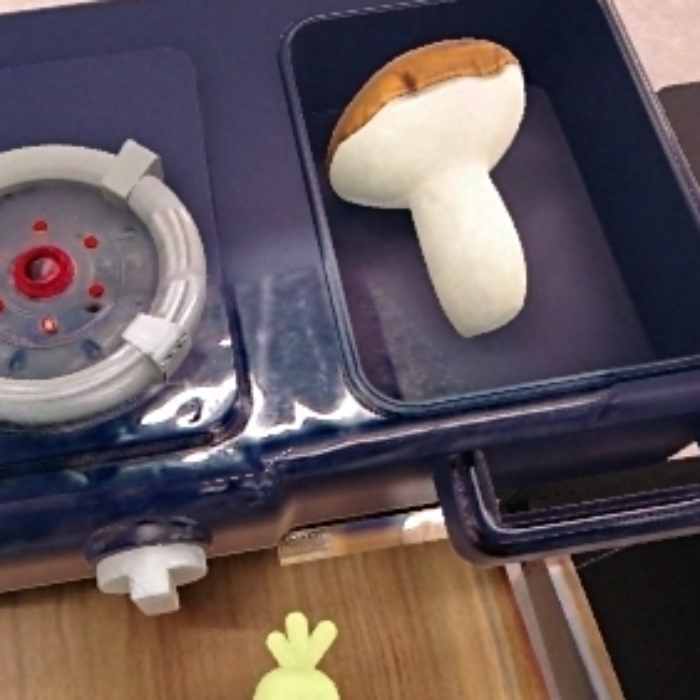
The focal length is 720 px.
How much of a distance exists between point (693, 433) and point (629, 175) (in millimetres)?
80

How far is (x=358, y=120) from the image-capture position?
0.211 metres

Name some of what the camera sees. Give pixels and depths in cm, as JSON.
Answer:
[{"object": "toy mushroom", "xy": [420, 132], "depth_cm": 20.8}]

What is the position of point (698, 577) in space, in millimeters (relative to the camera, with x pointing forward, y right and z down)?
(514, 236, 162)

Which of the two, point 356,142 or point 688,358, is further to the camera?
point 356,142

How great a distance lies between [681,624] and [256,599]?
0.454m

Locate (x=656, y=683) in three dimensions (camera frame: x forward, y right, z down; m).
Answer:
(0.570, 0.239, 0.268)

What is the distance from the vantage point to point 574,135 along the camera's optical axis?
26.2 centimetres

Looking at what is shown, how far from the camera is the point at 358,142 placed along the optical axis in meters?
0.211

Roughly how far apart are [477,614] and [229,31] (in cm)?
18.6

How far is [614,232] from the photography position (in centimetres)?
24.4

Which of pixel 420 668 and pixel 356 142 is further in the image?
pixel 356 142

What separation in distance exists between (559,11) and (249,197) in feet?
0.400

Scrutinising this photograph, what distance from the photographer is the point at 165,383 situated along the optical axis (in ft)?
0.552

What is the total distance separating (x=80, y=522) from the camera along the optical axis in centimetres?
15.6

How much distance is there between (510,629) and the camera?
0.646ft

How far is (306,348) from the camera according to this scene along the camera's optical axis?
0.181m
